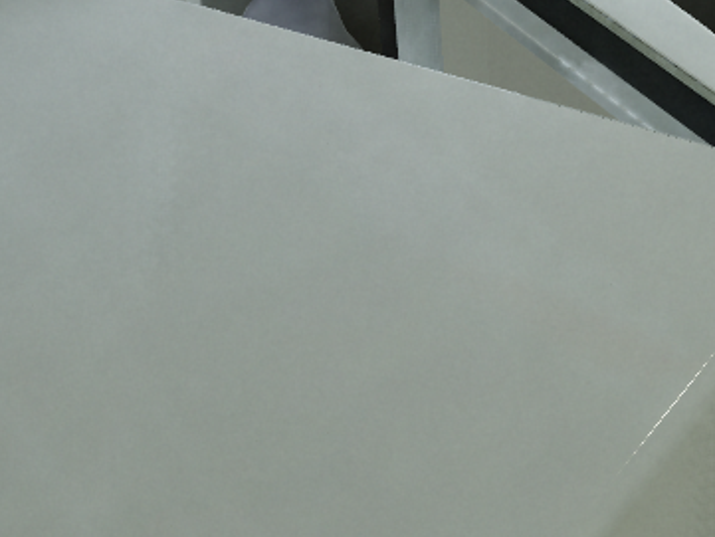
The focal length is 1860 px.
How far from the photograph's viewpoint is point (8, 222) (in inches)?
31.61

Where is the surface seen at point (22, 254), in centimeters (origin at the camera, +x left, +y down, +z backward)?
(14.0, -0.6, -78.3)

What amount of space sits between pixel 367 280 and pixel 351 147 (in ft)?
0.324

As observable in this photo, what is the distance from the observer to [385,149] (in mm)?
824

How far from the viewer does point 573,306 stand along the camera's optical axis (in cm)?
72.3

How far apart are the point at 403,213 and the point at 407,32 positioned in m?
0.352

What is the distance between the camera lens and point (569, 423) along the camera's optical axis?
0.669 m

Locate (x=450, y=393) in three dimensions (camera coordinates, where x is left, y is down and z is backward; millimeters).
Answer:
(-34, 46, -688)

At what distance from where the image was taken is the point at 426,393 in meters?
0.689

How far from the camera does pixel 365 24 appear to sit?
251.8 centimetres

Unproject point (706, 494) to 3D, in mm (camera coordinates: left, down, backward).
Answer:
(-133, 86, -706)

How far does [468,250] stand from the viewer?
0.758m

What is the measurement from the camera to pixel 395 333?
2.358 feet

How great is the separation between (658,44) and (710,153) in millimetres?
96

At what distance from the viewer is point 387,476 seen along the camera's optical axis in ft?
2.149
